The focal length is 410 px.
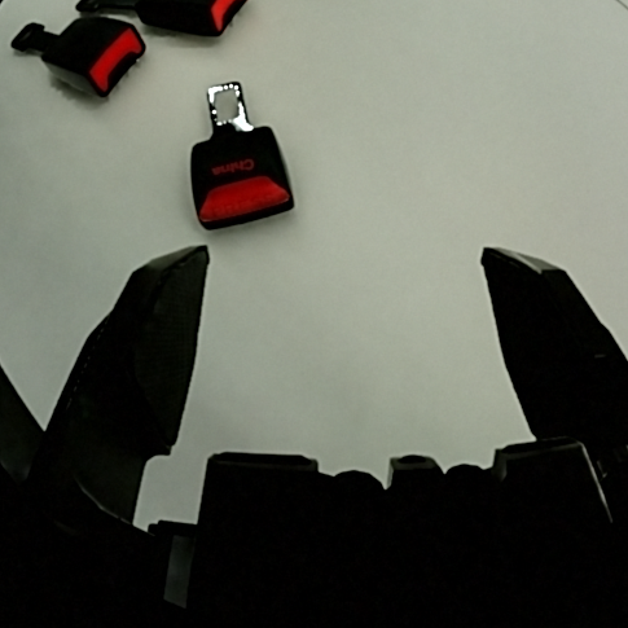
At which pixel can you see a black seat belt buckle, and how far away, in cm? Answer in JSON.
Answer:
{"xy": [110, 47], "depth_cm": 20.6}

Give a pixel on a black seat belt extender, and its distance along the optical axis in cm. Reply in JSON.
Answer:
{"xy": [224, 184], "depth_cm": 19.1}

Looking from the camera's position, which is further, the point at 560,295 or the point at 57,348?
the point at 57,348

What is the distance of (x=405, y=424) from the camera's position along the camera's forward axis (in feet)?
0.67

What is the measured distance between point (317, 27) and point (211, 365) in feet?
0.76

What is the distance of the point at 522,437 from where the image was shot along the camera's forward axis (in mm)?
203

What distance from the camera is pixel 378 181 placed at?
22.1 cm

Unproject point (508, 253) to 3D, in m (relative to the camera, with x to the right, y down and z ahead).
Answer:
(0.049, -0.015, 0.096)

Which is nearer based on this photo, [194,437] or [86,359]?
[86,359]

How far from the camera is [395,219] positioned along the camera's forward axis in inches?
8.60

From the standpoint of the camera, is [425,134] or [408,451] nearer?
[408,451]

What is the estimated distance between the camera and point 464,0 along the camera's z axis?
0.24 meters

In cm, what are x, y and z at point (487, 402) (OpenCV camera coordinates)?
(9.2, 4.9, 20.6)

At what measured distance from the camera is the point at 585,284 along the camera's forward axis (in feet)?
0.69

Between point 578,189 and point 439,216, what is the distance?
103 mm

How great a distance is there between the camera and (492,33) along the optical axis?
23.6 centimetres

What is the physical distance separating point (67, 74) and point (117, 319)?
0.25 metres

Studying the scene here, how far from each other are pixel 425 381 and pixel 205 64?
0.24m

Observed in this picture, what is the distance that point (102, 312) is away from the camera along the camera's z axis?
21.5cm
